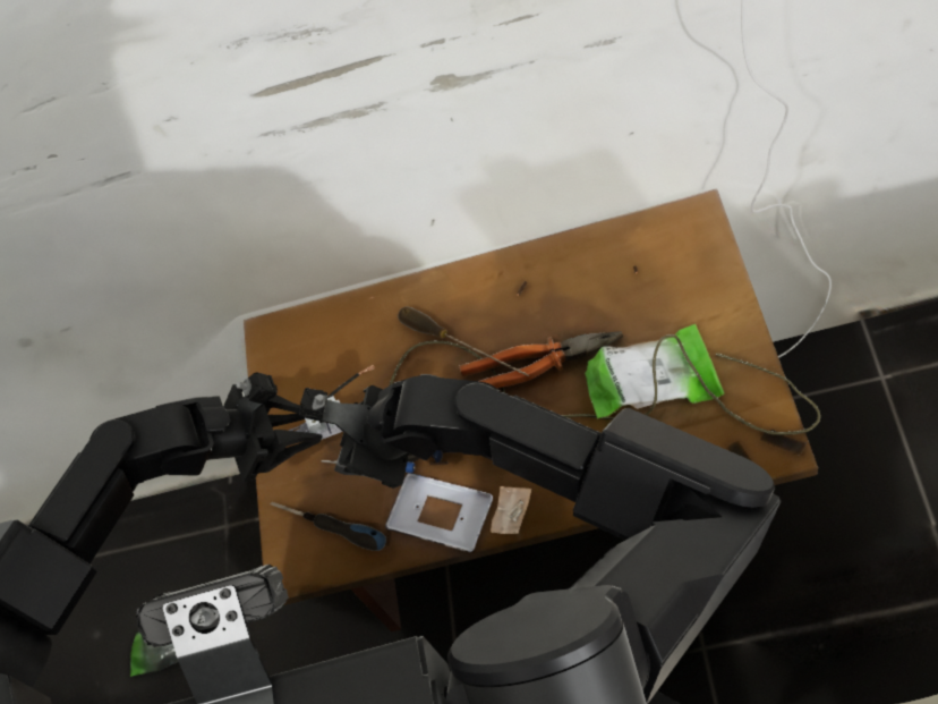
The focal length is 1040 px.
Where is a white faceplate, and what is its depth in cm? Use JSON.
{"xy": [398, 523], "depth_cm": 129.7}
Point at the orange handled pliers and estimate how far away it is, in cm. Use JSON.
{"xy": [564, 352], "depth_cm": 134.6}
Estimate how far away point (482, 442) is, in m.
1.067
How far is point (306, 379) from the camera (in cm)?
142.8
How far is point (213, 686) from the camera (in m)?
0.689
